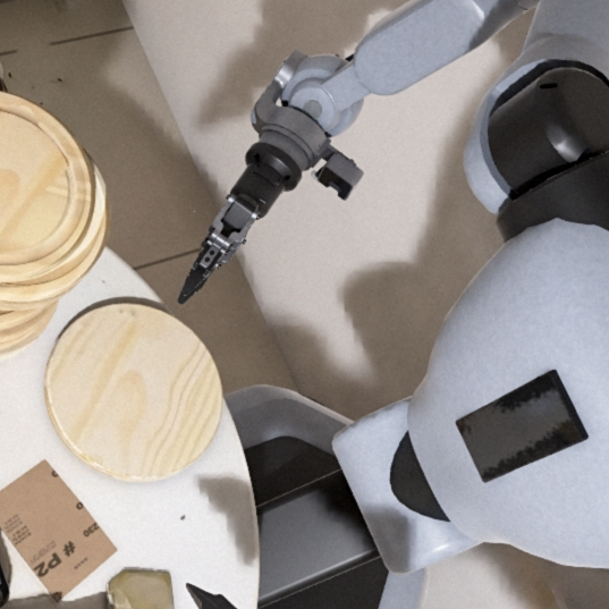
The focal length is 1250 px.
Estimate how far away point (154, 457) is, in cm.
137.0
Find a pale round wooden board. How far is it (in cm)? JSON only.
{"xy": [136, 398], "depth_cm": 138.4}
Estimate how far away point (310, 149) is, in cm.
141.2
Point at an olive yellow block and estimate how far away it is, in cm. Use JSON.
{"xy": [132, 608], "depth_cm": 131.9}
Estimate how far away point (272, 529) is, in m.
1.72
